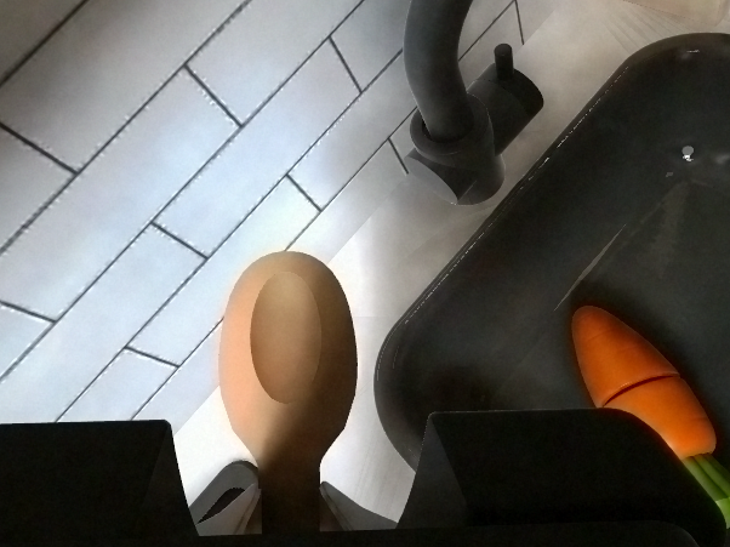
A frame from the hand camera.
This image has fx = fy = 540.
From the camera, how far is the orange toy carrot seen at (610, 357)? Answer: about 10.2 in
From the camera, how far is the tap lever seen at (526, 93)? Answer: about 9.6 in
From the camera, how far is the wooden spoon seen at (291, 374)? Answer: about 5.9 in
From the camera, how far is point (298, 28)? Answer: about 7.2 in
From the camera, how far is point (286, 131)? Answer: about 8.4 in
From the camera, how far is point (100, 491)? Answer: about 1.7 in
